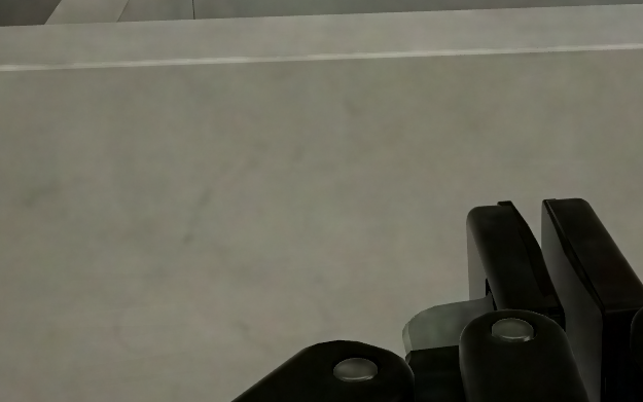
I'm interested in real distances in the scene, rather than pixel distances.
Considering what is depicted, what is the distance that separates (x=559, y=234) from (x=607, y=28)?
0.406 feet

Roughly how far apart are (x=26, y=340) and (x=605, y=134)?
15.4 cm

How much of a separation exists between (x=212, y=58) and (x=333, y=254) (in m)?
0.06

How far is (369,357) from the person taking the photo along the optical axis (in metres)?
0.12

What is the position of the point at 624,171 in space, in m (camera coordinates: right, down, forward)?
(0.073, -0.007, 0.269)

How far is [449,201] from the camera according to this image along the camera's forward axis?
0.27 meters

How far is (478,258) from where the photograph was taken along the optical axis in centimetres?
15.9

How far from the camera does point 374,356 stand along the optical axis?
0.401 ft

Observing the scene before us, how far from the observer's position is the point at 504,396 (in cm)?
11.2

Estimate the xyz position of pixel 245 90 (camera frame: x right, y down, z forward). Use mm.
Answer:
(-18, -25, 259)

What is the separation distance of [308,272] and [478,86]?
0.209ft

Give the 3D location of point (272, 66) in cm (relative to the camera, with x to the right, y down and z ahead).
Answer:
(-1.1, -3.1, 25.7)

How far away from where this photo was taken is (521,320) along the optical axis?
126 millimetres

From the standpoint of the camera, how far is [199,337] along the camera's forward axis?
0.29 m

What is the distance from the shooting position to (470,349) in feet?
0.40

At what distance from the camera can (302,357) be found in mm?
123
